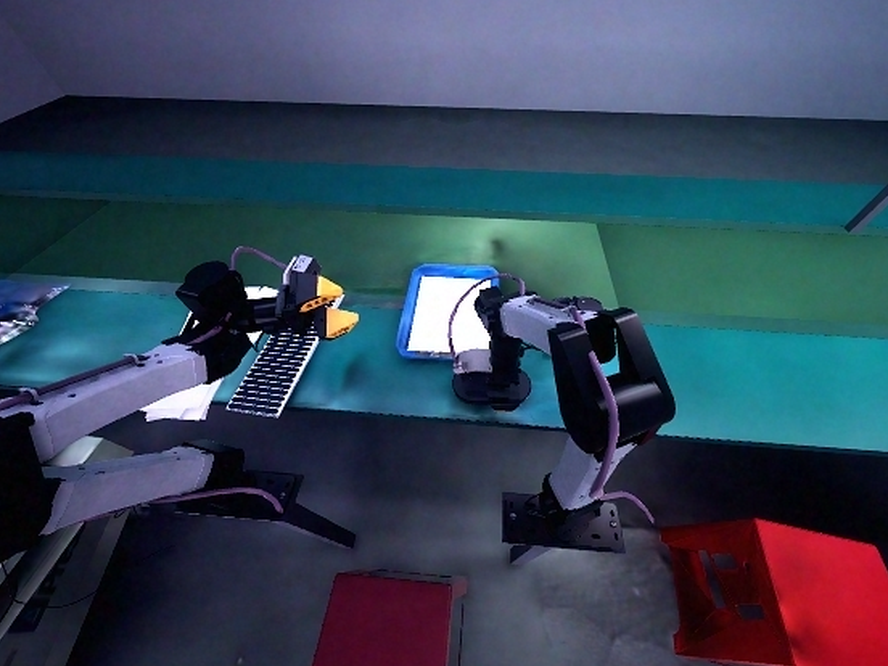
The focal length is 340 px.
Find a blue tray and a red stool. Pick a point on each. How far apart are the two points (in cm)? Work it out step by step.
Blue tray: pixel (406, 332), depth: about 86.9 cm
Red stool: pixel (390, 615), depth: about 74.2 cm
Gap across the image: about 61.7 cm
Depth gap = 86.9 - 74.2 = 12.7 cm
Total distance = sqrt(gap across the image^2 + depth gap^2) = sqrt(61.7^2 + 12.7^2) = 63.0 cm
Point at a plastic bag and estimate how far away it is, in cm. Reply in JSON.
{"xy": [0, 301], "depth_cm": 91.7}
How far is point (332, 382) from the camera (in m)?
0.79
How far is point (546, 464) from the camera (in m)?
1.39
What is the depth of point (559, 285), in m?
0.99
